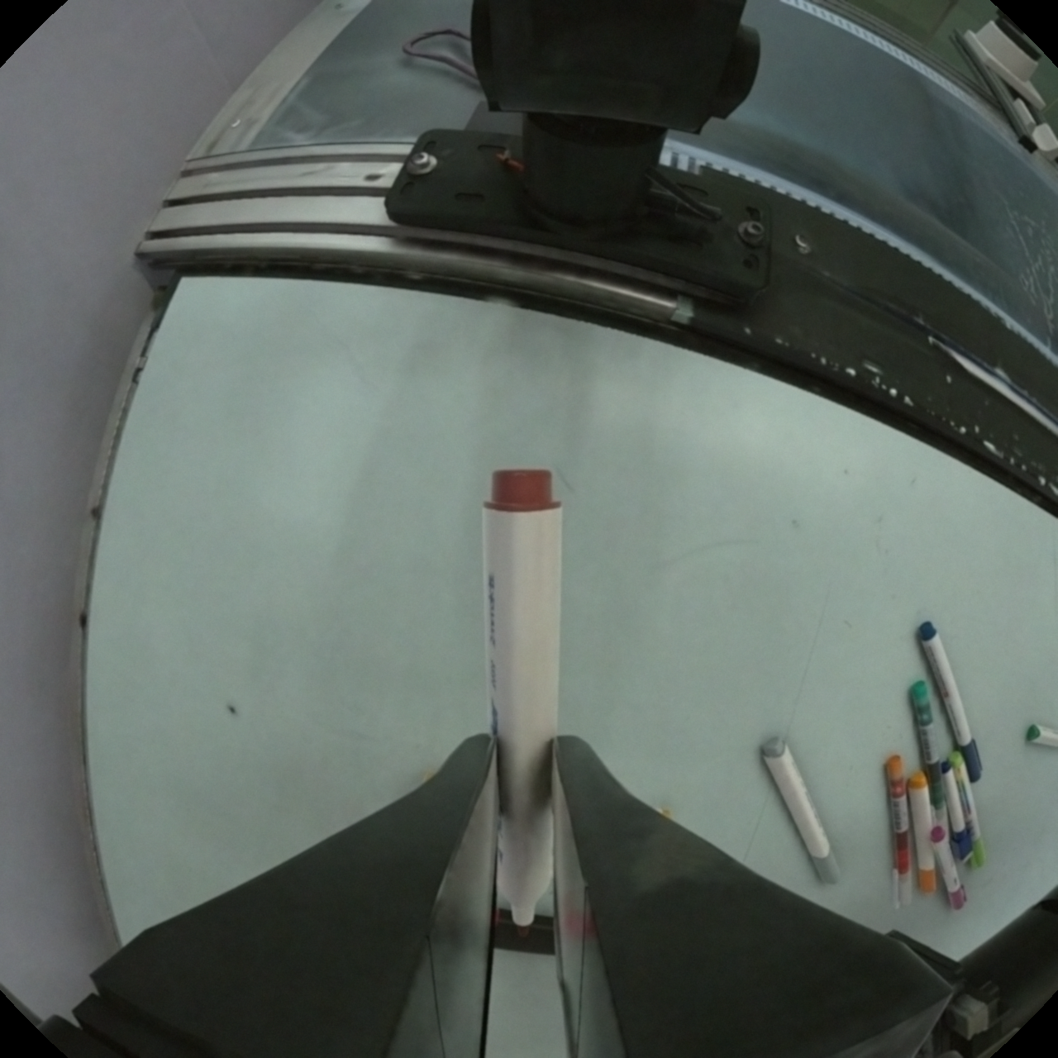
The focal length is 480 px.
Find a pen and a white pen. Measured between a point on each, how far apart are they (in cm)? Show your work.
Pen: pixel (898, 783), depth ≈ 19.8 cm
White pen: pixel (531, 673), depth ≈ 7.5 cm
Offset across the image ≈ 25.2 cm
Depth offset = 19.8 - 7.5 = 12.3 cm
Distance = sqrt(offset across the image^2 + depth offset^2) = sqrt(25.2^2 + 12.3^2) = 28.0 cm
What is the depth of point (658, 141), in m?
0.144
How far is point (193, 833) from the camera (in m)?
0.208
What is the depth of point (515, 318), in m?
0.225
